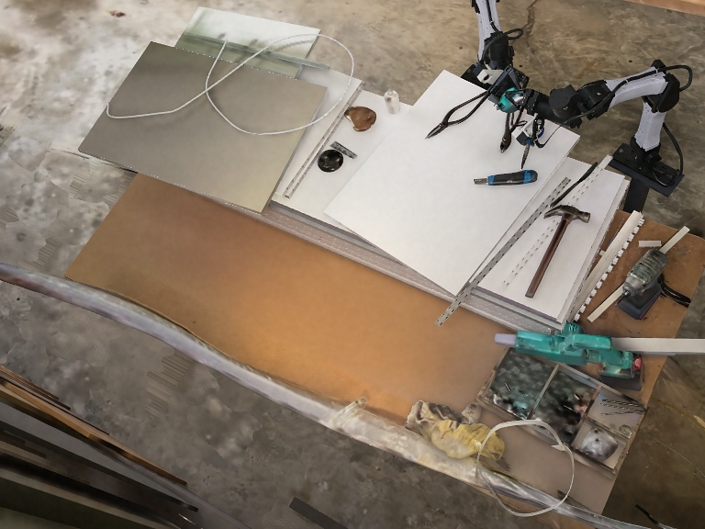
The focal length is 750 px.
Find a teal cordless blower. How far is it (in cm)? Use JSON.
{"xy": [576, 343], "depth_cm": 199.0}
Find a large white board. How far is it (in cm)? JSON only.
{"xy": [409, 180], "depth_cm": 229.7}
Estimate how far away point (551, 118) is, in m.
2.015
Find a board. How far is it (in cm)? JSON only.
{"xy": [265, 96], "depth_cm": 247.5}
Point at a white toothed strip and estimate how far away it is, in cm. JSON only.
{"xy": [595, 274], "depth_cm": 229.4}
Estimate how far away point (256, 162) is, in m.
2.361
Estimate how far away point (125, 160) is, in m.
2.459
